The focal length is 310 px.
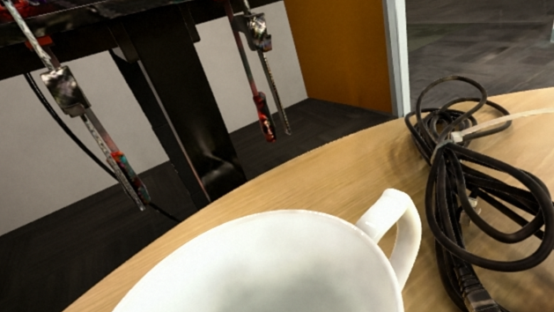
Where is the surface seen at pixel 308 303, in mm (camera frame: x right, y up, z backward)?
(16, -71, -141)

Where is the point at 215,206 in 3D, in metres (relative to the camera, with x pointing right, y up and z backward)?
(-0.058, -0.053, -0.321)

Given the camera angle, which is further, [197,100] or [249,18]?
[197,100]

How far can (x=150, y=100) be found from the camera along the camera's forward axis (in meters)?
1.231

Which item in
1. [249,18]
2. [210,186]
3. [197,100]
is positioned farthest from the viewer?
[210,186]

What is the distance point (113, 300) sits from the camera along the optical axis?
24.9 centimetres

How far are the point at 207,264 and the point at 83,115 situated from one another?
11.40 inches

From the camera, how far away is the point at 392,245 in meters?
0.205

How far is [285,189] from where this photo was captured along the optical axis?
31.1cm

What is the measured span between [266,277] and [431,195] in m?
0.126

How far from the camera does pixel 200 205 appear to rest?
1428 mm

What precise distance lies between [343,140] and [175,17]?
0.266 meters

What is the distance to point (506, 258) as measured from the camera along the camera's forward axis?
166 mm

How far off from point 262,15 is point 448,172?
283mm

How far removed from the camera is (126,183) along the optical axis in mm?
387

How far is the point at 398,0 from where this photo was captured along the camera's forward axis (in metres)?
1.649

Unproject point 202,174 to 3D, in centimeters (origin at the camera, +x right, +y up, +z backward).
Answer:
(-11.3, -3.2, -52.5)

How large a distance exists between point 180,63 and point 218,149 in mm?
137

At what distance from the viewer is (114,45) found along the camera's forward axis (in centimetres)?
43.4

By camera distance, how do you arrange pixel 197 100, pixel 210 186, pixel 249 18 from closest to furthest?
pixel 249 18
pixel 197 100
pixel 210 186

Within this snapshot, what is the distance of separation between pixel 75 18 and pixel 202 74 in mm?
155
